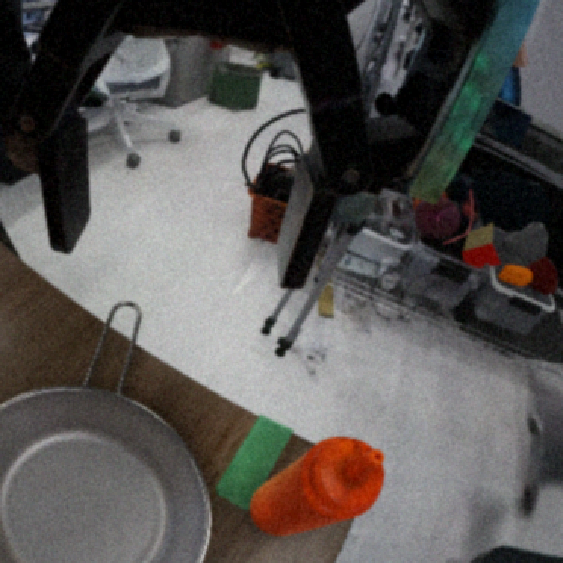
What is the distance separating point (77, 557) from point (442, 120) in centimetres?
23.6

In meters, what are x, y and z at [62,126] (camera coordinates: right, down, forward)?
(-0.056, -0.039, 0.081)

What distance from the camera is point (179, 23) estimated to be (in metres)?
0.061

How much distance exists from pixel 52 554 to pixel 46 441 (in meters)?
0.068

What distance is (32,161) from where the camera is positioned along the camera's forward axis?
0.268 ft

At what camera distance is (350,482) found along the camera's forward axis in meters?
0.124

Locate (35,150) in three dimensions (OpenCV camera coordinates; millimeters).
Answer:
(-64, -32, 80)

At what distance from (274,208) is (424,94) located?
1283 millimetres

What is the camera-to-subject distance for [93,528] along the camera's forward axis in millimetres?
156

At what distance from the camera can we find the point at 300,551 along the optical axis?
0.178 m

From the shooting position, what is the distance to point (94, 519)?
16.0 centimetres

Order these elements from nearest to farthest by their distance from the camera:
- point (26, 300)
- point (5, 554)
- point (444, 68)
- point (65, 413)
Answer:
point (444, 68) → point (5, 554) → point (65, 413) → point (26, 300)

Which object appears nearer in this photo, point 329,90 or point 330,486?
point 329,90

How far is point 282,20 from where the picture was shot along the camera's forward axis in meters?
0.063

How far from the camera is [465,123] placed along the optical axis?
0.244ft

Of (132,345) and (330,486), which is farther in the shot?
(132,345)

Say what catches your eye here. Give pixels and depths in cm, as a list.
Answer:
- silver pan (26, 510): 14.8 cm
- cable basket (268, 205): 134.7 cm
- orange squeeze bottle (344, 491): 12.3 cm

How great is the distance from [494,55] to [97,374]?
9.98 inches
